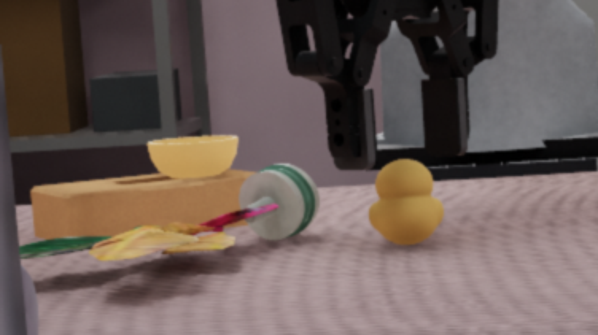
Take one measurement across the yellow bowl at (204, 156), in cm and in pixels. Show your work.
Physical size ≈ 4.5 cm
Edge pixels: (151, 159), (235, 155)
Size in pixels = √((235 - 151)² + (159 - 155)²) = 84 px
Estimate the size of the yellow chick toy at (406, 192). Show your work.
Physical size ≈ 4.1 cm
Edge pixels: (406, 159), (406, 244)
Size in pixels = 244 - 159 = 85 px
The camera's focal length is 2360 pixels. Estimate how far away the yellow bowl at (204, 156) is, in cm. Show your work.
Depth = focal length · physical size / size in pixels = 2360 · 4.5 / 84 = 126.4 cm
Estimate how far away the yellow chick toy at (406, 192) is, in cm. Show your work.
Depth = focal length · physical size / size in pixels = 2360 · 4.1 / 85 = 113.8 cm
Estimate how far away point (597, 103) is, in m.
1.61
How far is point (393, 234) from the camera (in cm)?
111.4
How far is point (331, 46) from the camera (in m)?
1.06
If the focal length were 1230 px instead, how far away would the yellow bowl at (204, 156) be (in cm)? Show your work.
Depth = focal length · physical size / size in pixels = 1230 · 4.5 / 84 = 65.9 cm
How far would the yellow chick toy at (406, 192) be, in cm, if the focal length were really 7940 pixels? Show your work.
Depth = focal length · physical size / size in pixels = 7940 · 4.1 / 85 = 383.0 cm
